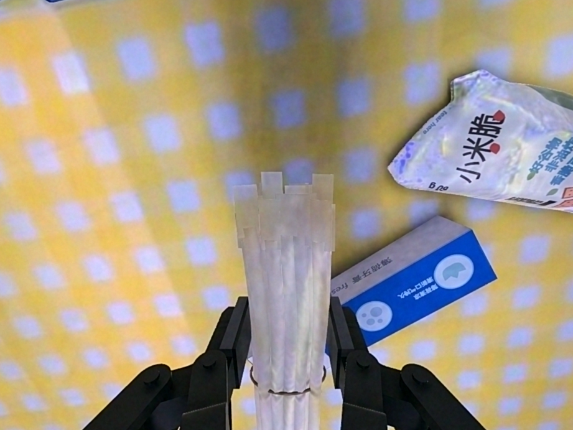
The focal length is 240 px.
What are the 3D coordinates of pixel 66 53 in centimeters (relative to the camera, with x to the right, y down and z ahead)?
(-16.6, -12.1, 19.2)

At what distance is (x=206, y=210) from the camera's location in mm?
224

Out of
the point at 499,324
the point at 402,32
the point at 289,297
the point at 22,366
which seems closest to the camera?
the point at 289,297

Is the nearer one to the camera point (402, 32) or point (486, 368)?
point (402, 32)

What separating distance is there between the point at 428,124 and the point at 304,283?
16.4 centimetres

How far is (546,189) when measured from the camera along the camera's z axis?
0.575 ft

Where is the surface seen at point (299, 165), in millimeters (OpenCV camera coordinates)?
(12, -42, 210)

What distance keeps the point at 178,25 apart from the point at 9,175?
197mm

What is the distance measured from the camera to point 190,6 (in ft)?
0.590

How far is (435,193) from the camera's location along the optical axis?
0.698 feet

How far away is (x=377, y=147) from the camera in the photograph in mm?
203

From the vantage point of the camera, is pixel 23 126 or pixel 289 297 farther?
pixel 23 126

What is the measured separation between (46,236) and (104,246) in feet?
0.176

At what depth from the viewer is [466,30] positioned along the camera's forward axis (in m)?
0.177

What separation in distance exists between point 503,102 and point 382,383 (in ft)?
0.663

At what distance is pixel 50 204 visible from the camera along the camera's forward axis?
0.747ft

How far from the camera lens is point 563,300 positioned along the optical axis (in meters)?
0.240
